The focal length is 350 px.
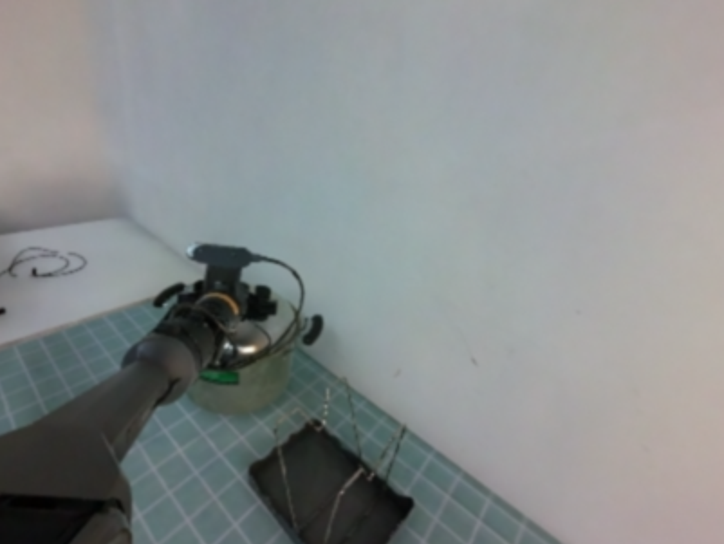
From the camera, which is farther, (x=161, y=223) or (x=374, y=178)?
(x=161, y=223)

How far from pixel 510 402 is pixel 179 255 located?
0.976 meters

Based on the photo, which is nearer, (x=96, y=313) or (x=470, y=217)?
(x=470, y=217)

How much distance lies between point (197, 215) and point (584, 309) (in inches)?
35.24

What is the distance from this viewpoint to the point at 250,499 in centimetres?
49.3

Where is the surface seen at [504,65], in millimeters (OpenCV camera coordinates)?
(162, -239, 405)

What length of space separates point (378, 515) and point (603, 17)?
638 millimetres

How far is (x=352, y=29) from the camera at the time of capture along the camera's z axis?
501mm

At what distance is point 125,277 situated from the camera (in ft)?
2.962

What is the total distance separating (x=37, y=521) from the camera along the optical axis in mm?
127

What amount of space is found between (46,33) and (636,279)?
4.892 feet

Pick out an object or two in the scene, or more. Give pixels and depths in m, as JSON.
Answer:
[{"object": "pot", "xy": [264, 389], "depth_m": 0.599}, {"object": "black rack", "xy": [315, 474], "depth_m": 0.541}]

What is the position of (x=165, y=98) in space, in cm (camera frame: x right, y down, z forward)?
(-54.1, -47.8, 87.8)

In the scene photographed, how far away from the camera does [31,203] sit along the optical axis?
1034 mm

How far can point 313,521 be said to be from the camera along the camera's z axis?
48.6cm

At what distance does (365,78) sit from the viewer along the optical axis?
0.512m

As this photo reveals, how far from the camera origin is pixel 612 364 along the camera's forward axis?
436mm

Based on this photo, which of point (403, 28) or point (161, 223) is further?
point (161, 223)
